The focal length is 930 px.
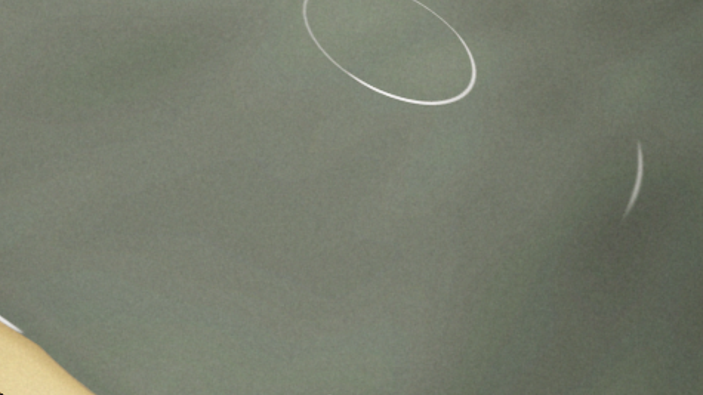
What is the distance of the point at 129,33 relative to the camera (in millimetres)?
197

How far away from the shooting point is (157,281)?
0.503 ft

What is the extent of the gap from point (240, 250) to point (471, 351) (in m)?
0.046

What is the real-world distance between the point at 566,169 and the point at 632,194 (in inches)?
0.71

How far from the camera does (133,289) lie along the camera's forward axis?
150mm

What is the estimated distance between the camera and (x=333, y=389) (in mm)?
152

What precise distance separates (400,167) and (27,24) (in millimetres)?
84

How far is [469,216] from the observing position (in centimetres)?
20.2

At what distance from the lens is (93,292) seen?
14.5 cm

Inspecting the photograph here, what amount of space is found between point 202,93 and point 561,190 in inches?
3.48

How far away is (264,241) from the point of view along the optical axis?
17.1cm

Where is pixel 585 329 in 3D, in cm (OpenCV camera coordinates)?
(4.6, 2.6, 19.0)

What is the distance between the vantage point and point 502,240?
7.90 inches

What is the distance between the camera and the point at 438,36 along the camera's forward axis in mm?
249

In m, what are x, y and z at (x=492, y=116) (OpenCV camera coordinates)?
(0.035, -0.020, 0.233)

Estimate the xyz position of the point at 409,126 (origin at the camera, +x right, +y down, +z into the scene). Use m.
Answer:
(0.013, -0.017, 0.216)
